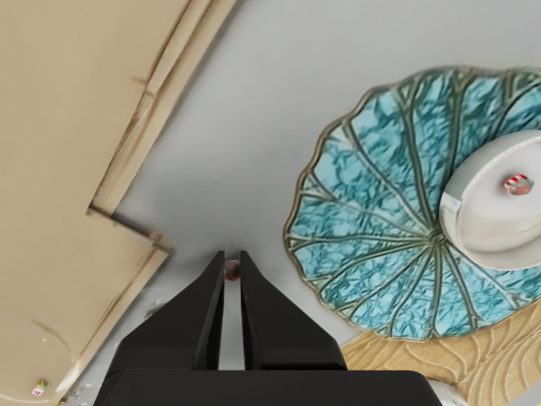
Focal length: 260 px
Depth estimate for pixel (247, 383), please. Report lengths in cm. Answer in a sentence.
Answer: The distance between the camera and pixel (247, 383) comes out to 6.2 cm.
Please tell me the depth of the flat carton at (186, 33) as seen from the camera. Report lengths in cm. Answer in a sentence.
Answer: The distance from the camera to the flat carton at (186, 33) is 8.8 cm.
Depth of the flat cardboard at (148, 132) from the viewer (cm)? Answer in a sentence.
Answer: The flat cardboard at (148, 132) has a depth from the camera of 10.7 cm.
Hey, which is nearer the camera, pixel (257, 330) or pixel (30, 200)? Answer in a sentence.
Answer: In the depth comparison of pixel (257, 330) and pixel (30, 200), the closer one is pixel (257, 330).
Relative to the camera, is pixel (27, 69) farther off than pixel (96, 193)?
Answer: No.
